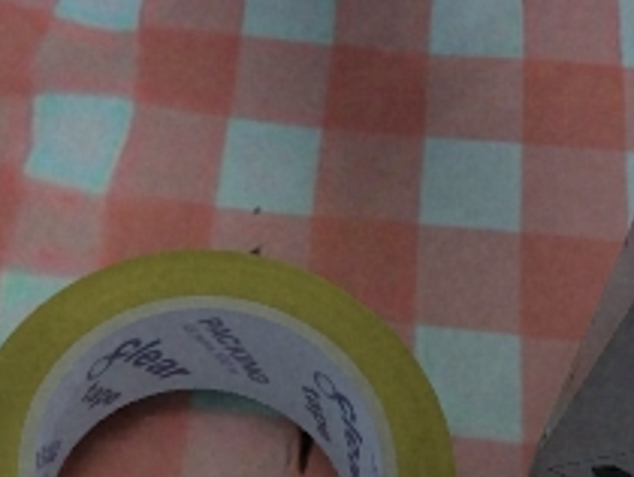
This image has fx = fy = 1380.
(1) Can you measure pixel <110, 315> to pixel <315, 381> in inches?
Solution: 2.1
(2) How far is pixel <261, 336> from me, looking through this camera in inches?
Solution: 13.0
(3) Give me the depth of pixel <315, 381>. (Unit: inches)
Solution: 13.1
(4) Pixel <312, 369> is how far from the camera in inches?
Solution: 13.0
(5) For this image, determine the depth of pixel <321, 436>. (Unit: inches)
Solution: 13.7
